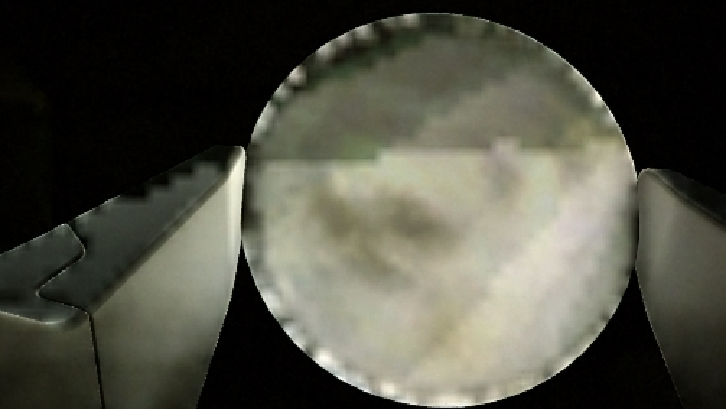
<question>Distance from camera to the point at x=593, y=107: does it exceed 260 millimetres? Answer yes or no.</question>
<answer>no</answer>
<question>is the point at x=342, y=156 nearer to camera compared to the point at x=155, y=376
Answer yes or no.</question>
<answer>no</answer>
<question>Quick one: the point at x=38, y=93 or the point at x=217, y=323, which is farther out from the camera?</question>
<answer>Given the point at x=217, y=323 and the point at x=38, y=93, the farther one from the lens is the point at x=38, y=93.</answer>
